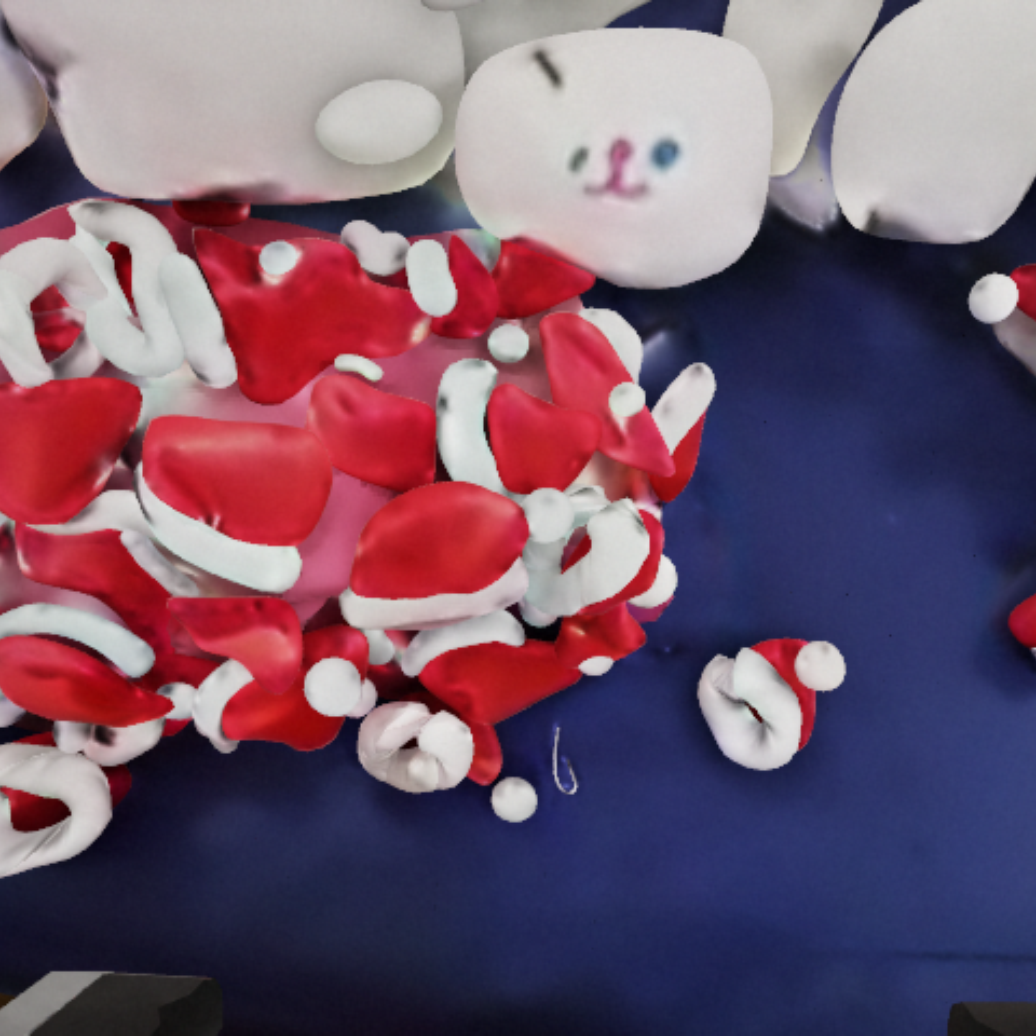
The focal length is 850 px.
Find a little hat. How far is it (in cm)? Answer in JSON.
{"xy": [456, 570], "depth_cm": 24.5}
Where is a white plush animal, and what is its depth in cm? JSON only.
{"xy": [700, 145], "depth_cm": 26.4}
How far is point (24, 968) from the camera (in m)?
0.317
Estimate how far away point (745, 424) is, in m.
0.320
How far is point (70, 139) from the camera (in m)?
0.275
